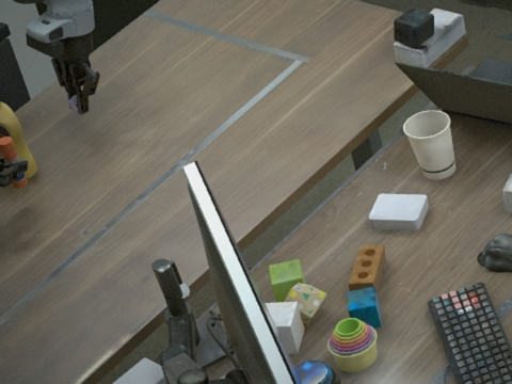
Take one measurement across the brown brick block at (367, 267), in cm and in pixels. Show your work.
Physical size ≈ 5.2 cm
Endpoints: (354, 264), (382, 272)
Apparent size = √((382 − 354)² + (272 − 264)²) = 29 px
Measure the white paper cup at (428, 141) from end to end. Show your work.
Physical size ≈ 12.9 cm
Endpoints: (425, 111), (433, 180)
Apparent size = √((433 − 425)² + (180 − 111)²) = 69 px
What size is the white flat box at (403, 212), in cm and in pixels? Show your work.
Physical size ≈ 10.0 cm
Endpoints: (371, 212), (426, 212)
Apparent size = 426 − 371 = 55 px
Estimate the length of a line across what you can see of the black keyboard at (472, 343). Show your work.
Physical size ≈ 10.4 cm
Endpoints: (446, 353), (504, 331)
Apparent size = √((504 − 446)² + (353 − 331)²) = 62 px
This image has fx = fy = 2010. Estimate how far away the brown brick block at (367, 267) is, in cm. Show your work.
Depth = focal length × physical size / apparent size = 2010 × 5.2 / 29 = 360.4 cm
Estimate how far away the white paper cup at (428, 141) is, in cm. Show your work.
Depth = focal length × physical size / apparent size = 2010 × 12.9 / 69 = 375.8 cm
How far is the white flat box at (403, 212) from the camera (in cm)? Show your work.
Depth = focal length × physical size / apparent size = 2010 × 10.0 / 55 = 365.5 cm
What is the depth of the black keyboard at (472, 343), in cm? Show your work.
Depth = focal length × physical size / apparent size = 2010 × 10.4 / 62 = 337.2 cm
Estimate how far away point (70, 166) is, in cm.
390.9
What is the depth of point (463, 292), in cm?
341.2
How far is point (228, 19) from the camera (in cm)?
423.2
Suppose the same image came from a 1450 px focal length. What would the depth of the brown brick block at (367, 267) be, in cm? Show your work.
Depth = focal length × physical size / apparent size = 1450 × 5.2 / 29 = 260.0 cm
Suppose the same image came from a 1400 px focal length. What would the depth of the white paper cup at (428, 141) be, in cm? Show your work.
Depth = focal length × physical size / apparent size = 1400 × 12.9 / 69 = 261.7 cm
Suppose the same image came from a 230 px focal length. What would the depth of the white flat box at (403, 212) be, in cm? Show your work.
Depth = focal length × physical size / apparent size = 230 × 10.0 / 55 = 41.8 cm
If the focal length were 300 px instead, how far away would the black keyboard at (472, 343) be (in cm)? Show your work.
Depth = focal length × physical size / apparent size = 300 × 10.4 / 62 = 50.3 cm
